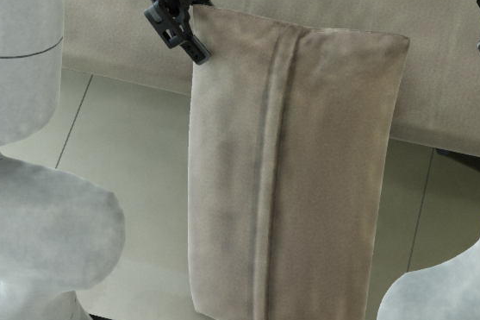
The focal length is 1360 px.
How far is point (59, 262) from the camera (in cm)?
122.2
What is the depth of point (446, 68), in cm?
179.8
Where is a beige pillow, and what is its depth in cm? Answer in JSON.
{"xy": [248, 244], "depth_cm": 182.5}
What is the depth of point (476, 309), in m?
1.094
